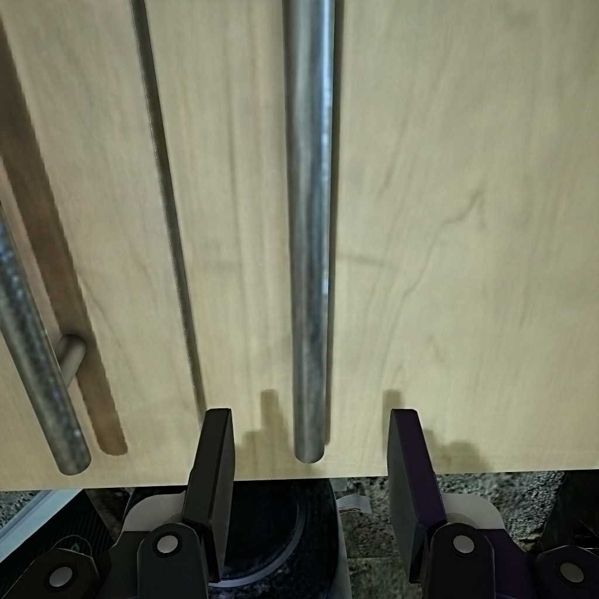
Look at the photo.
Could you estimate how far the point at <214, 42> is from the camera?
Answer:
148 mm
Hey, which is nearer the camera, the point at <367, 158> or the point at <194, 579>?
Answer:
the point at <194, 579>
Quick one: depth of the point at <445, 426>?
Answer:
239 mm
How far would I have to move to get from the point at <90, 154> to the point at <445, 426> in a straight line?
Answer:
182 mm
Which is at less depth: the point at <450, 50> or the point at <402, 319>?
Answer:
the point at <450, 50>
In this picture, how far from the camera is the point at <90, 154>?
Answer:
163 mm
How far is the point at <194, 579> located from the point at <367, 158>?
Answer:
127 mm
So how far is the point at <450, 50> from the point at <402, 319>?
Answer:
95 mm
